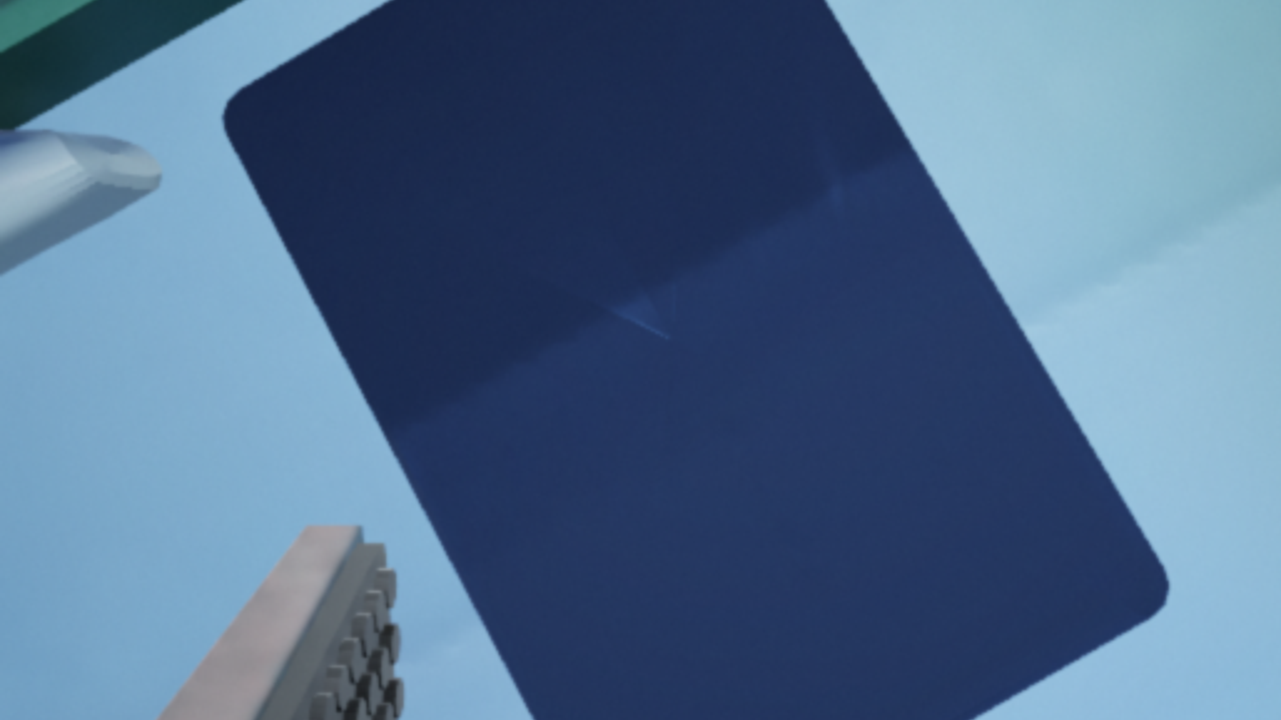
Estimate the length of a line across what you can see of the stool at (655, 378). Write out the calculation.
Actual span ~ 21.4 cm
Edges: (426, 515), (946, 205)
Apparent span = sqrt((946 - 426)**2 + (515 - 205)**2) = 605 px
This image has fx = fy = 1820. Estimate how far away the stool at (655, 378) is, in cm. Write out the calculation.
Depth = focal length * actual span / apparent span = 1820 * 21.4 / 605 = 64.4 cm
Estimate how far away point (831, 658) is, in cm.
62.5
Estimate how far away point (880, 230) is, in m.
0.641
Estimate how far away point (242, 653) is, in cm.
12.4
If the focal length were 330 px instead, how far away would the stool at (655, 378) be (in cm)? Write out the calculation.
Depth = focal length * actual span / apparent span = 330 * 21.4 / 605 = 11.7 cm
